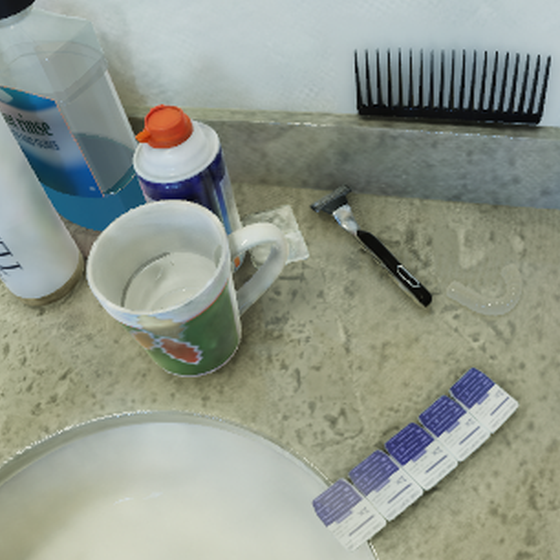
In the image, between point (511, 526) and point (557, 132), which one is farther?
point (557, 132)

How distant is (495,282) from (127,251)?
0.929ft

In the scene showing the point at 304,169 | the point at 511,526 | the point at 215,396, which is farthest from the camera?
the point at 304,169

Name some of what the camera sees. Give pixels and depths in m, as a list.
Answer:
- purple white packet strip (425, 462): 0.350 m
- mug (183, 328): 0.343 m
- black razor (346, 220): 0.475 m

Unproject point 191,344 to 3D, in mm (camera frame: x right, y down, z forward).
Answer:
(-57, 43, 365)

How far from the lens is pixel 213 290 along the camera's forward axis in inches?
13.17

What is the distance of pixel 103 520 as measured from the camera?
481 millimetres

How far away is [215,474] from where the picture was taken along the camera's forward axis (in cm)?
45.3

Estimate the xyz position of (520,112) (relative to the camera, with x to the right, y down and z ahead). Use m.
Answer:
(0.192, -0.119, 0.401)

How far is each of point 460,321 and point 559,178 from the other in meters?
0.148

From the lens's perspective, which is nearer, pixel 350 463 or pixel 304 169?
pixel 350 463

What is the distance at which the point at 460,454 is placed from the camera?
350mm

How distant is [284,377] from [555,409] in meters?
0.197

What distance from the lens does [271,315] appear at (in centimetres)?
43.9

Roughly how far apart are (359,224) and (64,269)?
254mm

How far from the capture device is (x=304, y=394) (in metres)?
0.398

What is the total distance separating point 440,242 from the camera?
0.459 meters

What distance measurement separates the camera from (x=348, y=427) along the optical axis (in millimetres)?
380
